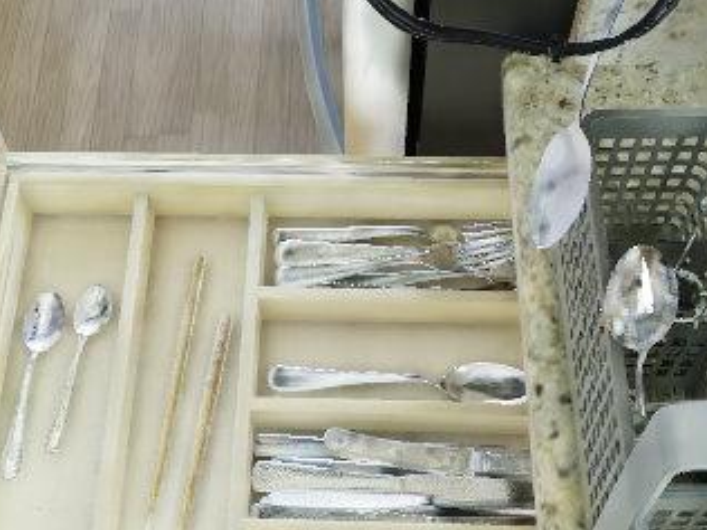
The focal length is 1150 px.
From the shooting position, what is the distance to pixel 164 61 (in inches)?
82.20

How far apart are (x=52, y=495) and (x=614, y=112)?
491 mm

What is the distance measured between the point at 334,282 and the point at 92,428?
224 mm

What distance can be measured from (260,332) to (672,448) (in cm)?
46.1

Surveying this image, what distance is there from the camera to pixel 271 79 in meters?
2.066

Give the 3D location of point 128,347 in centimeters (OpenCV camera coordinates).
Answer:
(-17.4, 6.4, 87.4)

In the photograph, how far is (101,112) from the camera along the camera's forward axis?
2.030m

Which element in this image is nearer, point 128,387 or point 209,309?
point 128,387

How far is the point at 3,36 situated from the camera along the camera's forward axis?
6.951 ft

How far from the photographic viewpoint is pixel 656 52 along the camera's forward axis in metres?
0.892

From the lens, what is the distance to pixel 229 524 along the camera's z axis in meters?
0.807

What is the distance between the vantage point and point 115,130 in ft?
6.594

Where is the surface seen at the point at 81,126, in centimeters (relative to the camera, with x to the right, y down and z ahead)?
(-48.3, -24.5, 201.5)

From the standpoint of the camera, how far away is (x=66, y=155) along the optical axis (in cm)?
95.1

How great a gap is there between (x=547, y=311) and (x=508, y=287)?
134 mm
